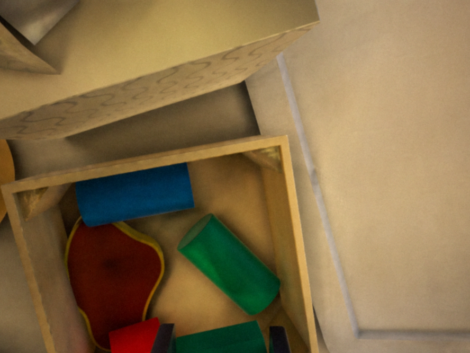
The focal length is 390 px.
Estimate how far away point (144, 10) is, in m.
0.102
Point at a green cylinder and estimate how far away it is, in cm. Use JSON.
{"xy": [234, 282], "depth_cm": 22.3}
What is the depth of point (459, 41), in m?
0.176
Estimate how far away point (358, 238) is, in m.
0.230
